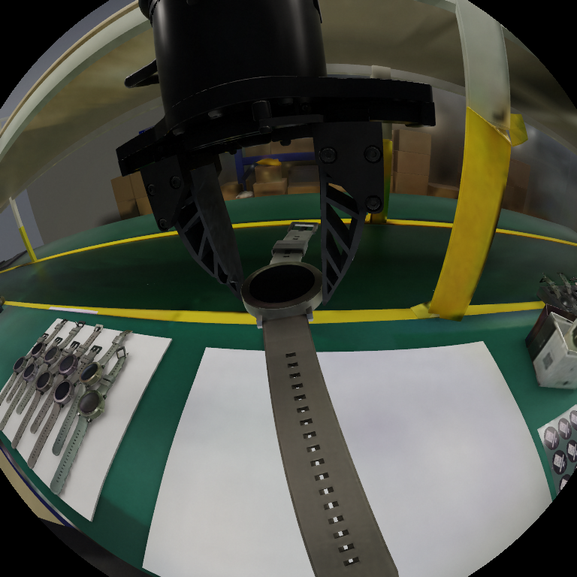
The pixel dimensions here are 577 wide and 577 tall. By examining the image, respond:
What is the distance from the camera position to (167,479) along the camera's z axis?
0.519ft

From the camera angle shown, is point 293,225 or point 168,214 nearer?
point 168,214

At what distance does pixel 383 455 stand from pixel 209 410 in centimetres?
19.3

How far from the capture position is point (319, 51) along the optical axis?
5.0 cm

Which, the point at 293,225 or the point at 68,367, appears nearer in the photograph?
the point at 293,225

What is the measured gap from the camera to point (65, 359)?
0.878 feet

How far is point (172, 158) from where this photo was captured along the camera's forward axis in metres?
0.08

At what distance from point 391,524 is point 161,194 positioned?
0.943 ft

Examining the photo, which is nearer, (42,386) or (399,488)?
(399,488)

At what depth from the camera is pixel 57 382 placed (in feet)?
0.77

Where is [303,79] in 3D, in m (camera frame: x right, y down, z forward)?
(0.004, -0.063, 0.050)

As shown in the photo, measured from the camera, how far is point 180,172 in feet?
0.26

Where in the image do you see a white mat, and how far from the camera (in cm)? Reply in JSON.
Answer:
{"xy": [127, 394], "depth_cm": 24.3}

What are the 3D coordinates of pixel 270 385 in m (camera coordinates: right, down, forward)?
(-0.007, 0.039, 0.088)

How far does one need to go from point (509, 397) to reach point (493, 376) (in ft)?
0.14

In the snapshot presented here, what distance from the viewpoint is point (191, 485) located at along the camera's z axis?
0.16m

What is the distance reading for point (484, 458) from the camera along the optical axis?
13.6 centimetres

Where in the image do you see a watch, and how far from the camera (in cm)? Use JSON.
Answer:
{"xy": [273, 298], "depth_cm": 11.7}

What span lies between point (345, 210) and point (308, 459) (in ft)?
0.29
